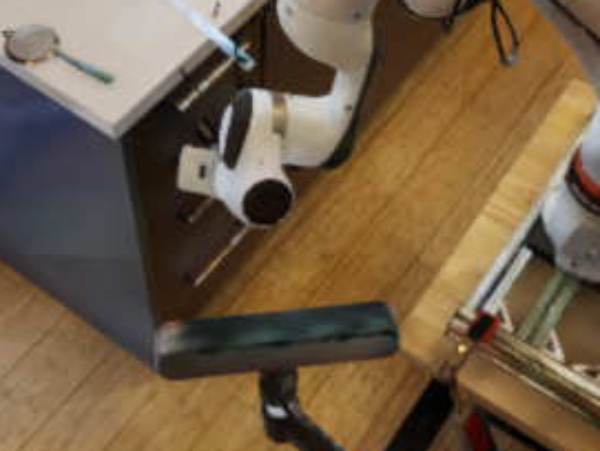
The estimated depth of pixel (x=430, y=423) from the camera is 1.96 metres.
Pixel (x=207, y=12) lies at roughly 1.46 metres from the camera.
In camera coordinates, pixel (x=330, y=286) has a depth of 2.26 metres.
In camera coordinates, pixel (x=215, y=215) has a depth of 1.89 metres.
